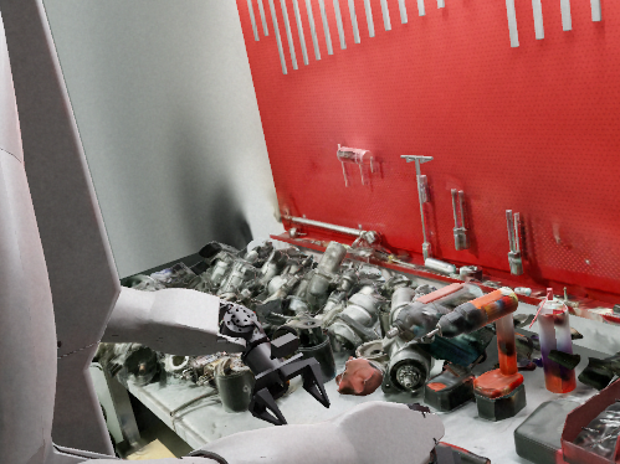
Q: Not the pixel distance, the real one: how far is the red parts bin near x=616, y=448 from the spot at pixel x=429, y=326? No need to be exact. Answer in a sentence.
A: The distance separating the red parts bin near x=616, y=448 and the spot at pixel x=429, y=326 is roughly 0.4 m.
Q: Work out how far the red parts bin near x=616, y=448 is from the camera's viewpoint. No need to be exact. Answer in a sentence.
A: The red parts bin near x=616, y=448 is at a depth of 0.9 m.
Q: For the spot at pixel x=415, y=165 and the spot at pixel x=256, y=17, whose distance to the camera is larger? Answer in a sentence.
A: Between the spot at pixel x=415, y=165 and the spot at pixel x=256, y=17, the object deeper in the scene is the spot at pixel x=256, y=17.
Q: Estimate the distance from the camera to the spot at pixel x=606, y=117. No need to be exact. Answer in a sentence.
A: The distance between the lens and the spot at pixel x=606, y=117 is 1.2 m.
